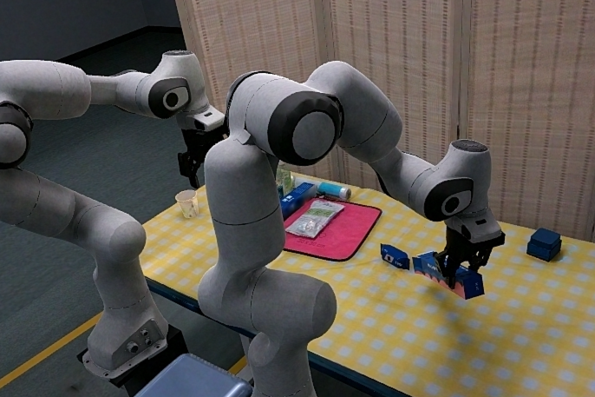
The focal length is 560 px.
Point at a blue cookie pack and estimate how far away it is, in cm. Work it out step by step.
Location: (403, 261)
Endpoints: (380, 250), (409, 264)
Span in the image = sqrt((409 - 380)**2 + (264 - 250)**2) = 32 px
Actual span ~ 9.2 cm
Distance from the camera = focal length * actual span / span in the image = 560 * 9.2 / 32 = 161.0 cm
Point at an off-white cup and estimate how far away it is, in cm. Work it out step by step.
Location: (186, 199)
Endpoints: (185, 190), (188, 217)
Span in the image = sqrt((188 - 185)**2 + (217 - 190)**2) = 27 px
Actual span ~ 9.8 cm
Distance from the camera = focal length * actual span / span in the image = 560 * 9.8 / 27 = 203.3 cm
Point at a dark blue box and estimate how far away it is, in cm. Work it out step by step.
Location: (551, 244)
Endpoints: (529, 239), (560, 250)
Span in the image = sqrt((560 - 529)**2 + (250 - 239)**2) = 33 px
Actual span ~ 9.3 cm
Distance from the camera = focal length * actual span / span in the image = 560 * 9.3 / 33 = 157.8 cm
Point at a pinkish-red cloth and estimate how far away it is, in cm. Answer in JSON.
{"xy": [343, 225], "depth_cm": 174.9}
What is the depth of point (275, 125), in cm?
74.4
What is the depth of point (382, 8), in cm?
185.5
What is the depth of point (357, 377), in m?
1.247
